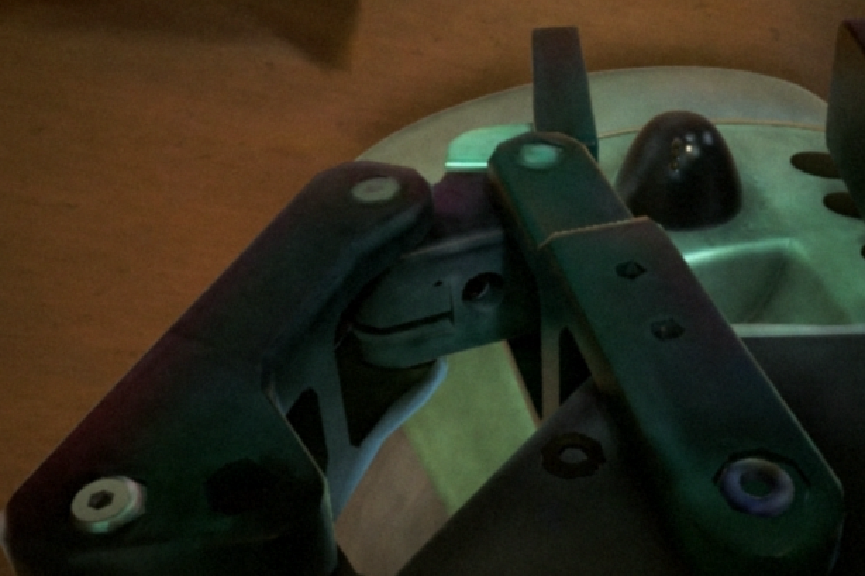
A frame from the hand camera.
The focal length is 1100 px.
[request] What's the remaining forward stroke to point x=316, y=6?
[reply] about 7.1 cm
[request] I'd like the distance from the camera to point x=738, y=6.
[reply] about 26.9 cm
[request] Which way is point x=738, y=6 from the fingertips, left or right, and how far?
[reply] 2.5 cm to the right
[request] left/right distance from the fingertips to point x=316, y=6
[reply] 7.3 cm to the left
